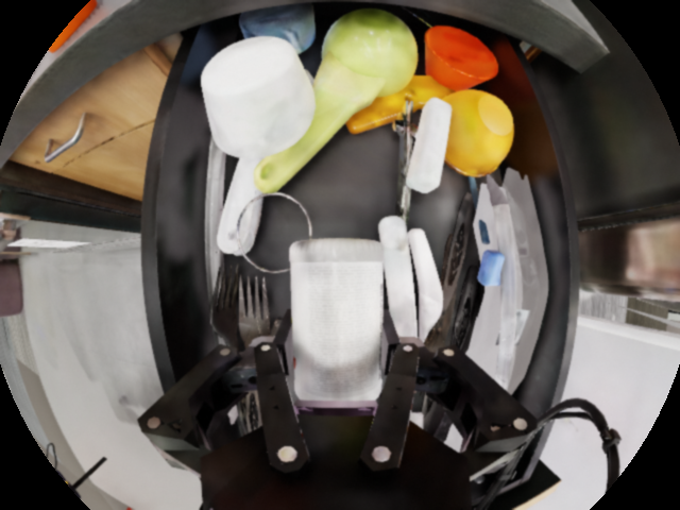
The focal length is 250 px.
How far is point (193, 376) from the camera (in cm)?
7.9
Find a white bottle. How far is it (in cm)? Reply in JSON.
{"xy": [326, 351], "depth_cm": 11.1}
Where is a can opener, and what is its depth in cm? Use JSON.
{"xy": [437, 120], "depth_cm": 13.8}
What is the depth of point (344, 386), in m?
0.110
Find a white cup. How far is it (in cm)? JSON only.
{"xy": [244, 73], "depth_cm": 10.6}
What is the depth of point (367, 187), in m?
0.179
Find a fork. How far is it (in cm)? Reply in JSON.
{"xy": [252, 330], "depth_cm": 17.3}
